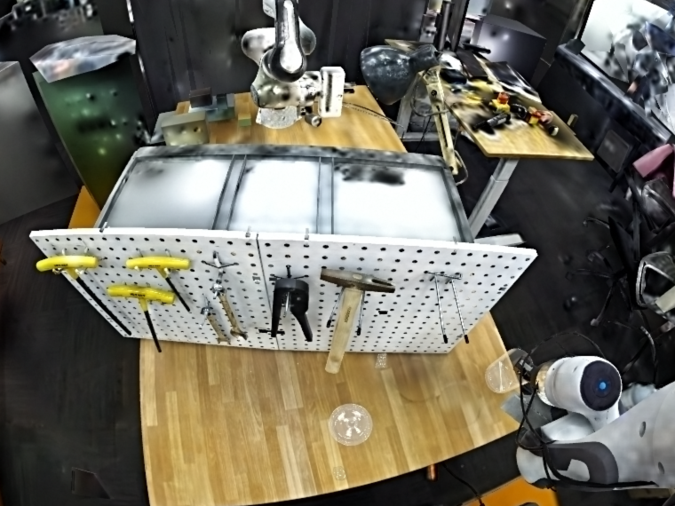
[request] How far does the camera sit from the clear round lid @ [347, 430] (centimeters)? Return JSON.
[reply] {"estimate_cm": 63.8}
[request] depth from camera for the hammer @ [359, 281]
Give it in centimeters. Return JSON.
[reply] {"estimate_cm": 46.7}
[request] The desk lamp @ [393, 74] and the spot at pixel [510, 265]: which is further from the camera? Return JSON.
[reply] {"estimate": "desk lamp @ [393, 74]"}
[request] For the log: distance between the hammer @ [359, 281] and the clear round lid @ [347, 430] (centimeters)? Return JSON.
[reply] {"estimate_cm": 37.0}
[request] Is the spot at pixel [607, 327] nearer to the camera than the large wrench @ [223, 292], or the other way round? Return JSON.
[reply] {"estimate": "large wrench @ [223, 292]"}
